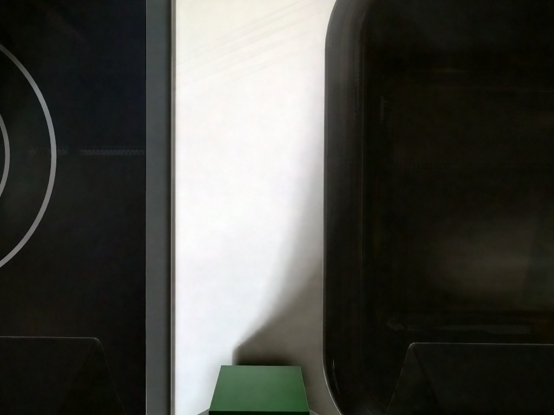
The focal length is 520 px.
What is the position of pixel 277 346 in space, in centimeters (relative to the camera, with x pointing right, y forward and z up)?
(0.0, 17.5, -4.7)

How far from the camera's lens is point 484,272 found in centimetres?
23.8

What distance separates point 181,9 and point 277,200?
7.1 centimetres

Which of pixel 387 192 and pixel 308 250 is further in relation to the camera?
pixel 387 192

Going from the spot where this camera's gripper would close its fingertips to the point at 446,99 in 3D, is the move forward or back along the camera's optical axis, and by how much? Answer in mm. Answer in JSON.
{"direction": "forward", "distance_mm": 77}

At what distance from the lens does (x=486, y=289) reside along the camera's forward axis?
23.8 centimetres

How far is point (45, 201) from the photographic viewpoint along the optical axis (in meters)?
0.167

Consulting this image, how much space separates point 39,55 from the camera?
167mm

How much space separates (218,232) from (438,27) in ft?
0.406

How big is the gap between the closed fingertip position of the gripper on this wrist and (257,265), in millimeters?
48

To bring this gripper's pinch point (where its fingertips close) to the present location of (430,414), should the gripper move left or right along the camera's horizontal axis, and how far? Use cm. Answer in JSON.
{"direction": "right", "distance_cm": 2.1}

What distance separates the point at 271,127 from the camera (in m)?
0.173

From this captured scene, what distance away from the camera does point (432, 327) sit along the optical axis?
0.235 metres

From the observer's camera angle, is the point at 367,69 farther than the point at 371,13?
Yes

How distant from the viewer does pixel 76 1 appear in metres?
0.167

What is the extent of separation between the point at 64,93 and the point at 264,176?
0.231 ft

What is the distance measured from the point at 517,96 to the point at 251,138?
0.138m

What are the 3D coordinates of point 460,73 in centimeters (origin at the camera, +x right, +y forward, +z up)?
(8.3, 23.4, 6.1)

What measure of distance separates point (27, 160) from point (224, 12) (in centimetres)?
8.1

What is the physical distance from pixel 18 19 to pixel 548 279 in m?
0.241

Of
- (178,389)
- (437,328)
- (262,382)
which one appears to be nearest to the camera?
(262,382)

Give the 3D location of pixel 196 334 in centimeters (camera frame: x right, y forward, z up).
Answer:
(-2.7, 17.4, -4.3)

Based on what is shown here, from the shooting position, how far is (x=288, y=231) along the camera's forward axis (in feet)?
0.572

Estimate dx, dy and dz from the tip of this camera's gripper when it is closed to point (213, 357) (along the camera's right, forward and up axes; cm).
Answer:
(-1.5, 1.5, 1.5)

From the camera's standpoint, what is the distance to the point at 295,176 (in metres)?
0.174

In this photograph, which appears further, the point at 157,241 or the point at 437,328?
the point at 437,328

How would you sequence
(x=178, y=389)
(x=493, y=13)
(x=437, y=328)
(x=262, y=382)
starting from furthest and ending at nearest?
(x=437, y=328) > (x=493, y=13) > (x=178, y=389) > (x=262, y=382)
